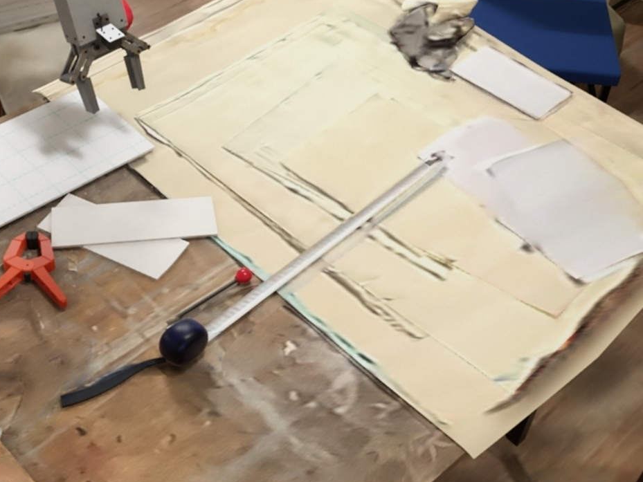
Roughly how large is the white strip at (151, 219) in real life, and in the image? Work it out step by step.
True span ≈ 24.6 cm
Edge pixels: (51, 228), (214, 215)
Span in the image = √((214 - 51)² + (228 - 215)²) = 164 px
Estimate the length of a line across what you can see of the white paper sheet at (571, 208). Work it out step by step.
True span ≈ 36.6 cm
Edge pixels: (460, 125), (633, 255)
Span in the image = √((633 - 460)² + (255 - 125)²) = 216 px
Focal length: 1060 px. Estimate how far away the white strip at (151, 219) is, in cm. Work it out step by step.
Depth = focal length · true span / span in the image = 1060 · 24.6 / 164 = 159.0 cm
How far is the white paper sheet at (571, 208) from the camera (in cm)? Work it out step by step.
Depth = focal length · true span / span in the image = 1060 · 36.6 / 216 = 179.6 cm
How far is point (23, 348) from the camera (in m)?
1.442
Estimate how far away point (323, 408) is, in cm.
140.3
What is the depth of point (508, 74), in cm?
191.8
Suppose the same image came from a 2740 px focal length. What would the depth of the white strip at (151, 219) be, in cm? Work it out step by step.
Depth = focal length · true span / span in the image = 2740 · 24.6 / 164 = 411.0 cm
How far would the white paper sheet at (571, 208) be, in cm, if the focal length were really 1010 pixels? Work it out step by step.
Depth = focal length · true span / span in the image = 1010 · 36.6 / 216 = 171.1 cm
